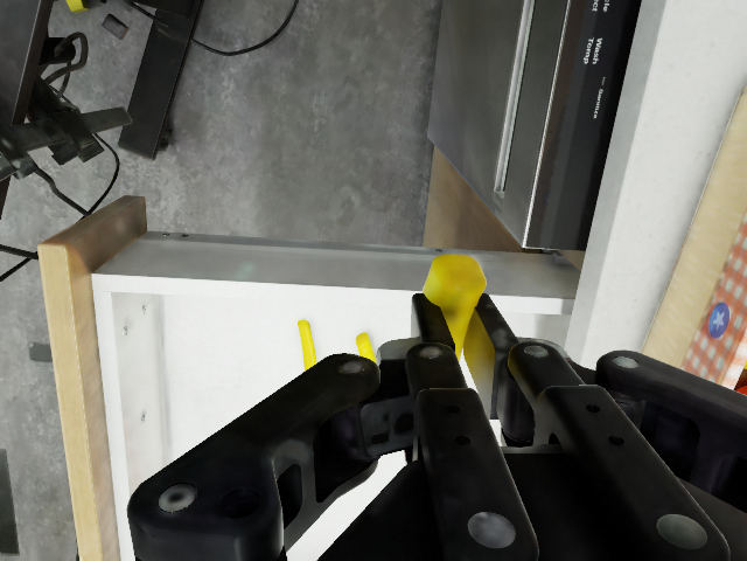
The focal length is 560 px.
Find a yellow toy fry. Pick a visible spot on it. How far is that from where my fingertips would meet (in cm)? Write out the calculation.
Where the fingertips would meet: at (447, 322), depth ≈ 17.4 cm
Yellow toy fry: at (454, 297), depth ≈ 15.4 cm
Forward = object depth - fingertip depth = 15.4 - 17.4 = -2.0 cm
Right of the fingertips ≈ -0.1 cm
Down from the fingertips ≈ -0.8 cm
Total distance = √(forward² + right² + down²) = √((-2.0)² + (-0.1)² + (-0.8)²) = 2.2 cm
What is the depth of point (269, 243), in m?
0.493
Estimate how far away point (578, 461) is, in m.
0.091
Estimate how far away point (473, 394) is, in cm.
10.3
